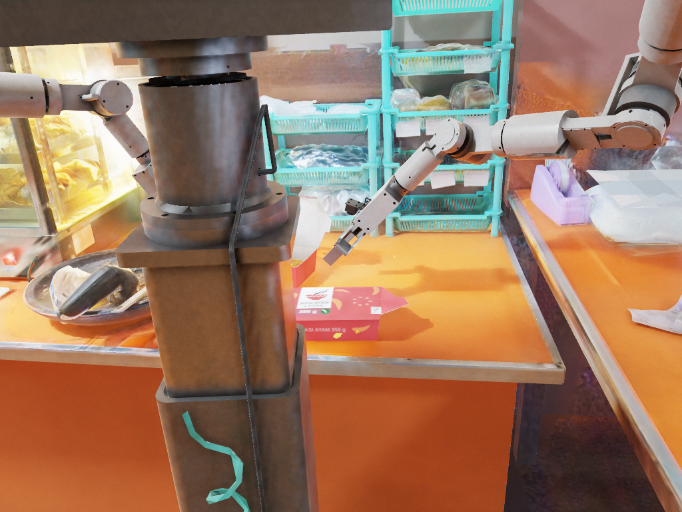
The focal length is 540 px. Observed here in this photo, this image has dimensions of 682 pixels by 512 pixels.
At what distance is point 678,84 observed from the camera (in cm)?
70.7

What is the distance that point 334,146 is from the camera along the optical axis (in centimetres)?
146.8

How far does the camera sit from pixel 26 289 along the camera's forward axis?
3.548 ft

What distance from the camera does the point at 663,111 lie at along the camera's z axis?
27.70 inches

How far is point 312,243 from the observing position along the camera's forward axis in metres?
1.240

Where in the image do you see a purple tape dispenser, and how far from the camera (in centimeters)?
(567,191), 123.6 centimeters

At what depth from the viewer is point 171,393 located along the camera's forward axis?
519 mm

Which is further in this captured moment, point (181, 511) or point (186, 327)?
point (181, 511)

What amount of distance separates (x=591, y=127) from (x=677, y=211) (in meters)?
0.481

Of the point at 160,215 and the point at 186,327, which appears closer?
the point at 160,215

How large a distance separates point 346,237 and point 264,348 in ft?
2.208

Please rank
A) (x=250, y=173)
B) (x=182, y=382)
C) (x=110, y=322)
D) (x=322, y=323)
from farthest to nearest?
1. (x=110, y=322)
2. (x=322, y=323)
3. (x=182, y=382)
4. (x=250, y=173)

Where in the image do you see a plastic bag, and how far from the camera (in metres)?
(638, 189), 1.143 metres

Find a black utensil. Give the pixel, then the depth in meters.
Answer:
(124,281), 1.073 meters

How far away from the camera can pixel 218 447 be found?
49.8 cm

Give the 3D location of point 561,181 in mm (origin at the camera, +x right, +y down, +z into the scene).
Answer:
(505, -171, 1226)

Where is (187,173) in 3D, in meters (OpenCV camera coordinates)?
(-0.128, -0.068, 0.445)

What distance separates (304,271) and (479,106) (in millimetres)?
584

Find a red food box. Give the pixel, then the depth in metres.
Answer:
(325, 311), 0.953 metres

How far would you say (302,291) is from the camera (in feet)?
3.380

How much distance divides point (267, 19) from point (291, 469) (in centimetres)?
41.8

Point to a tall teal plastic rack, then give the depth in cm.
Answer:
(390, 164), 136.3 cm
